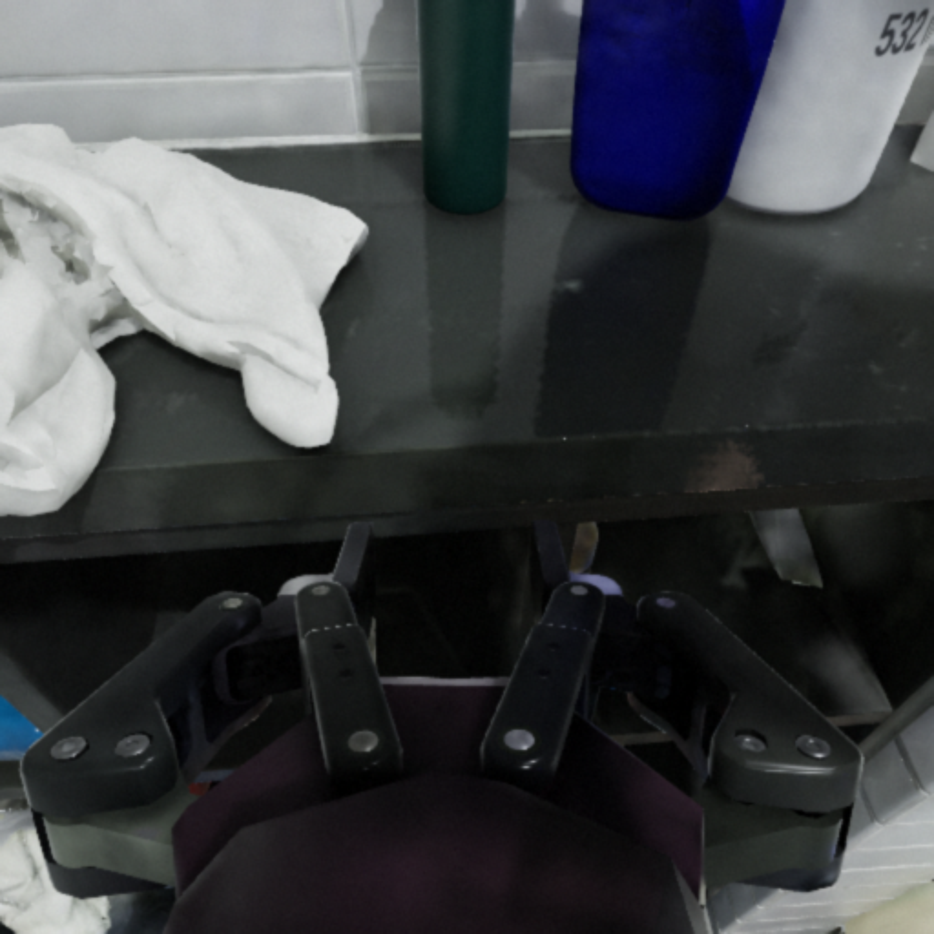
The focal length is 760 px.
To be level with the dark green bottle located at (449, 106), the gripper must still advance 14 centimetres.
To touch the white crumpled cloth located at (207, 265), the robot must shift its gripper 9 centimetres left, 7 centimetres up and 8 centimetres forward.
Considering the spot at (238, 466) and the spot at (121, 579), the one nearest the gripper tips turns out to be the spot at (238, 466).
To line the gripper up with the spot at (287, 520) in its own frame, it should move 6 centimetres left and 2 centimetres down.
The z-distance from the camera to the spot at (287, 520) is 29 centimetres.
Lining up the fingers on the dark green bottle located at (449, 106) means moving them 0 centimetres left and 13 centimetres up.
